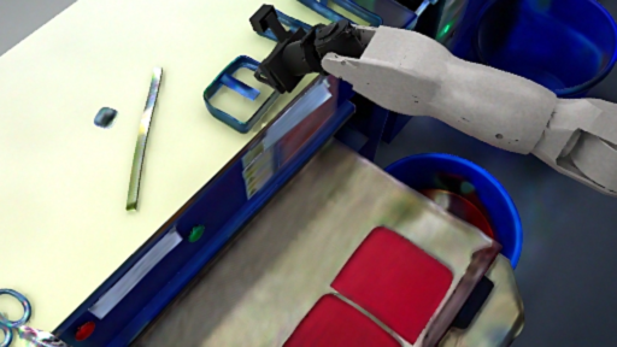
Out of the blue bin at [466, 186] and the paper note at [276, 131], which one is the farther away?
The blue bin
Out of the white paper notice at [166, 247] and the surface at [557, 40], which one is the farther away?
The surface at [557, 40]
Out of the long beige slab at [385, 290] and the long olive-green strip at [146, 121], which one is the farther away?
The long beige slab
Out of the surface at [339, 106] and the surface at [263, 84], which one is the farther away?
The surface at [339, 106]
